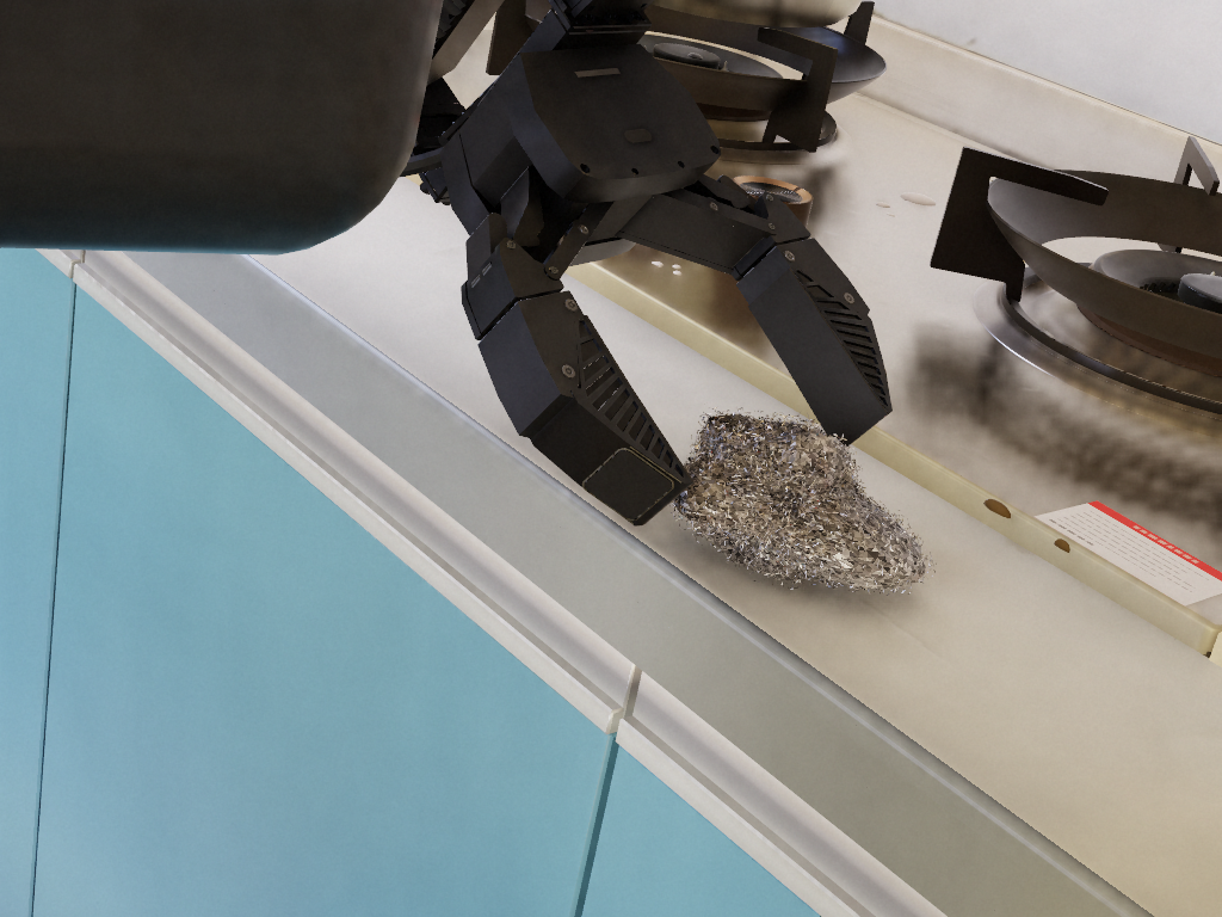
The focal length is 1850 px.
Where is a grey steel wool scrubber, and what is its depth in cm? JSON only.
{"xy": [803, 527], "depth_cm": 59.6}
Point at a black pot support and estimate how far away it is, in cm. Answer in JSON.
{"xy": [1103, 201], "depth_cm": 86.6}
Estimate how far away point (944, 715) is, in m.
0.555
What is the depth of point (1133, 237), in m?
0.963
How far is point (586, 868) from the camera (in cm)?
72.8
